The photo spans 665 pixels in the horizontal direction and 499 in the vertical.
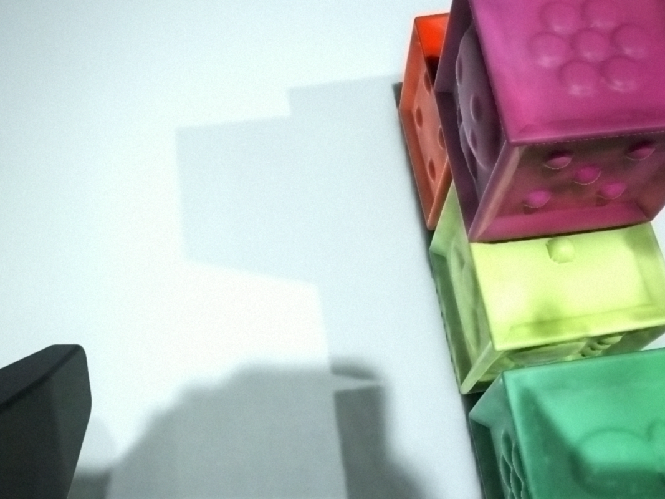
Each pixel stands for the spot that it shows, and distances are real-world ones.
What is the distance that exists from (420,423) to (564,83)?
0.399 ft

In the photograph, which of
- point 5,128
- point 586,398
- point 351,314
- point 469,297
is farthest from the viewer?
point 5,128

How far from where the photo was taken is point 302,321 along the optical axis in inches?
10.58

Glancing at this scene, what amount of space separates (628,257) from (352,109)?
12.4 cm

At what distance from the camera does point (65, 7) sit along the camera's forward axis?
32.4 centimetres

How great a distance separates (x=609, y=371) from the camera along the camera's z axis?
20.8 cm

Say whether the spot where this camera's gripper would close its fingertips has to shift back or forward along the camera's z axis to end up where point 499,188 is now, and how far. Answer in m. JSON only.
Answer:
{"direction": "forward", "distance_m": 0.083}

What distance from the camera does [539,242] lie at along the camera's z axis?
0.226 metres

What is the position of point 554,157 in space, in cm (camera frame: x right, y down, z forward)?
(5.3, -2.2, 18.7)

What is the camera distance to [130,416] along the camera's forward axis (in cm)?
25.5

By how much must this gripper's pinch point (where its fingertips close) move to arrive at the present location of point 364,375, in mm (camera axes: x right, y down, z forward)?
(1, 24, 151)

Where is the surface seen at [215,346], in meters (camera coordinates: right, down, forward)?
(-0.039, 0.033, 0.265)

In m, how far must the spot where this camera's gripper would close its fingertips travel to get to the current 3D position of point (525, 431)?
0.102

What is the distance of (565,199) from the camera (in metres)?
0.211

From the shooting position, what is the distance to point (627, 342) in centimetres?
23.9

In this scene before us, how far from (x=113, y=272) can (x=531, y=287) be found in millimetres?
144

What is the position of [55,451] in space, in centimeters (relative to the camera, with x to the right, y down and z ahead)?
(-3.4, 2.5, 9.5)

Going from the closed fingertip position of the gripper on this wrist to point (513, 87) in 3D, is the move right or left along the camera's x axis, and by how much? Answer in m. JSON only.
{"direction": "right", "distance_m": 0.032}

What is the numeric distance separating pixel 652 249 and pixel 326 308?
0.106 metres

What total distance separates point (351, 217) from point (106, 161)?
0.095m

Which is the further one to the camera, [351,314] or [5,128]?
[5,128]

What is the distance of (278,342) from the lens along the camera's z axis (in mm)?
266

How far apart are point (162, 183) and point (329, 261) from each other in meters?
0.069

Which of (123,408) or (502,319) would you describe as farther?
(123,408)

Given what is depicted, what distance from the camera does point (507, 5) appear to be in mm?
192

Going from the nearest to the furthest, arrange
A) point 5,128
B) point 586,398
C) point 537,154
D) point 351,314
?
point 537,154
point 586,398
point 351,314
point 5,128

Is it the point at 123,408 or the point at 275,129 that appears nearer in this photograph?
the point at 123,408
